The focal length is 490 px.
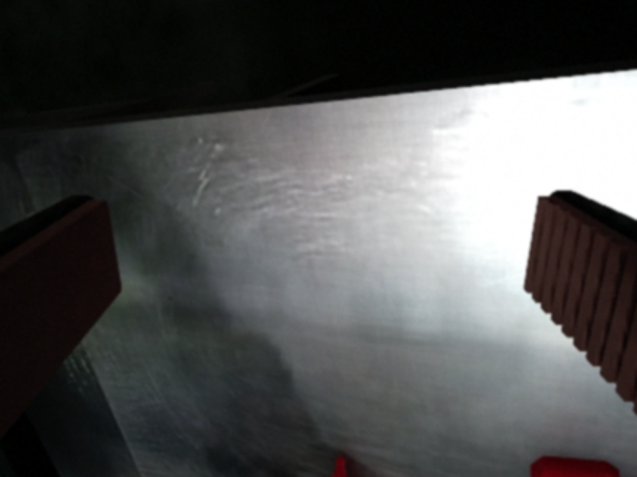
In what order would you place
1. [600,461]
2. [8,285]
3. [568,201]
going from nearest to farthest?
[8,285] → [568,201] → [600,461]

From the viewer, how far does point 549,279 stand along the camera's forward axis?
0.088 metres

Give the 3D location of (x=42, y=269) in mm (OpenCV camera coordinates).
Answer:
(-40, 4, 70)

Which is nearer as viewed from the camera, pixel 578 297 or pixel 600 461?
pixel 578 297

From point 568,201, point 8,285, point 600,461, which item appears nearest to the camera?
point 8,285

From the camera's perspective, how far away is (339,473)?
310mm

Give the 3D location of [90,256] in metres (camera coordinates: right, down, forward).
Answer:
(-0.040, 0.003, 0.085)

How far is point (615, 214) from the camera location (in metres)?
0.078

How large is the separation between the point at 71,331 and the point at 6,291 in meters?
0.018

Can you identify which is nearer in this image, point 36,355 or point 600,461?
point 36,355

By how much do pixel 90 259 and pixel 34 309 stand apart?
0.018 meters

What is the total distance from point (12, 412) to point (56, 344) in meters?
0.013

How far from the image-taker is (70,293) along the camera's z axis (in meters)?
0.078

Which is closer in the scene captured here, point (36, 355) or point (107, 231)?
point (36, 355)

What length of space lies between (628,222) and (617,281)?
0.45 inches

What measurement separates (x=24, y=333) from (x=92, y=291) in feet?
0.067

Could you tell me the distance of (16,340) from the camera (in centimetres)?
6.4

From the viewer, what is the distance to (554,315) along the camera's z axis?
86mm

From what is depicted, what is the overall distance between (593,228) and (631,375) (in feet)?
0.073

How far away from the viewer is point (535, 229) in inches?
3.67

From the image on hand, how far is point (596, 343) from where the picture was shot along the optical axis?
0.073m

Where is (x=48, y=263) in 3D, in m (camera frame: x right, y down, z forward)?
(-0.040, 0.004, 0.072)

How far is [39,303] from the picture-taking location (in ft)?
0.227
